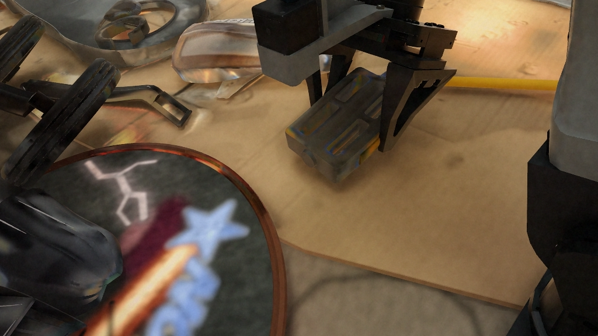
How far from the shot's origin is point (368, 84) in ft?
1.14

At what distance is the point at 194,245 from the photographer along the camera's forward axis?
0.28 metres

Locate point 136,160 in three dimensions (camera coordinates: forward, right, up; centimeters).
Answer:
(35.4, -14.5, 0.7)

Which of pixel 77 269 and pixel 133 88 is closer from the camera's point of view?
pixel 77 269

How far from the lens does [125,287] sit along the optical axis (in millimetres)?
270

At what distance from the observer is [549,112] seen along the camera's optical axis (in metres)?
0.35

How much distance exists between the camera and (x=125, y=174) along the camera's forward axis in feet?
1.13

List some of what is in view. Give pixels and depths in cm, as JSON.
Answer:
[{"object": "black training wheel", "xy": [30, 168], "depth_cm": 30.1}, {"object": "beige flat pointed scrap", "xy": [224, 92], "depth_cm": 43.3}, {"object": "dark grey bicycle pedal", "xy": [351, 102], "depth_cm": 33.5}]

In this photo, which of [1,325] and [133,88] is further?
[133,88]

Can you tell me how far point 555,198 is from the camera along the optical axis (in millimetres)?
147

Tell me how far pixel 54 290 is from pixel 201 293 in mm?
96

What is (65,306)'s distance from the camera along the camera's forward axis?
0.26 meters

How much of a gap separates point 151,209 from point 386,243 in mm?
183

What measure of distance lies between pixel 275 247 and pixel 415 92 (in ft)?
0.53

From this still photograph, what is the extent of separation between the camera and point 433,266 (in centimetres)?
27.0

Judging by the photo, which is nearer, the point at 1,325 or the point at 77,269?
the point at 1,325

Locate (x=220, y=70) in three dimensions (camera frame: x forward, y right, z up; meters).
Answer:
(0.429, -0.085, 0.106)

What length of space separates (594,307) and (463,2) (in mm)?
451
